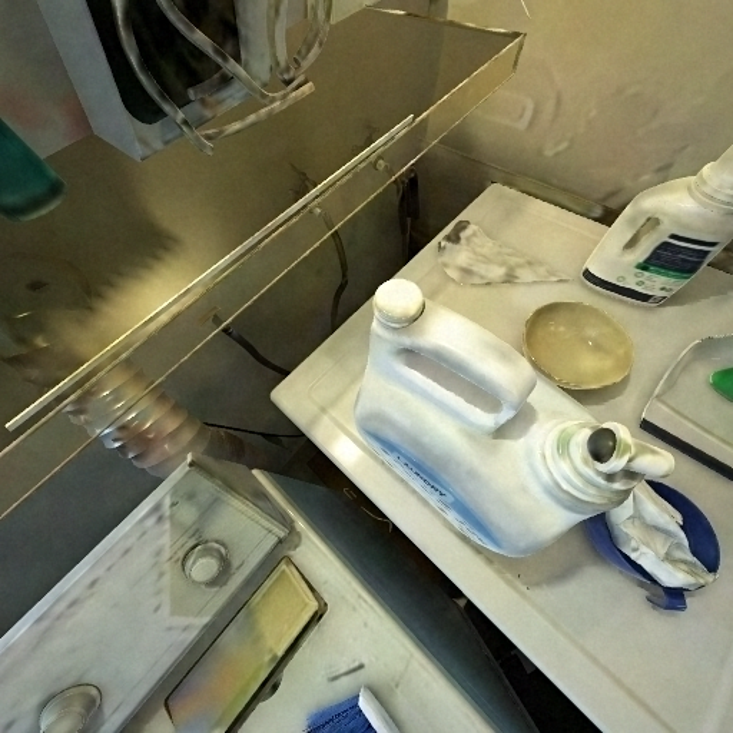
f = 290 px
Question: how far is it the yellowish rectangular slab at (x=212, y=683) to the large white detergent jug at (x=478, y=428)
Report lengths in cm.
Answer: 49.1 centimetres.

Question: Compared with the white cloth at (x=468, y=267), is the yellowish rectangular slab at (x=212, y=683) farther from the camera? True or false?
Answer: False.

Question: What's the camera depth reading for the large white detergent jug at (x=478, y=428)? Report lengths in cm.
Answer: 22.6 centimetres.

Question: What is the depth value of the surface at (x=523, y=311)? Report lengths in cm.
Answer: 50.1 centimetres.

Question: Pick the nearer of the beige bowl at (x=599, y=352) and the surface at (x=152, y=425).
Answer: The surface at (x=152, y=425).

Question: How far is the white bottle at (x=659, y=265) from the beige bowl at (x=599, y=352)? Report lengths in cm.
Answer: 14.8 centimetres.

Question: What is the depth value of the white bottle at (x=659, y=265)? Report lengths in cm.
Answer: 42.1 centimetres.

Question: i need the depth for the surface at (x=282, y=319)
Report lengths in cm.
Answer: 80.2 centimetres.

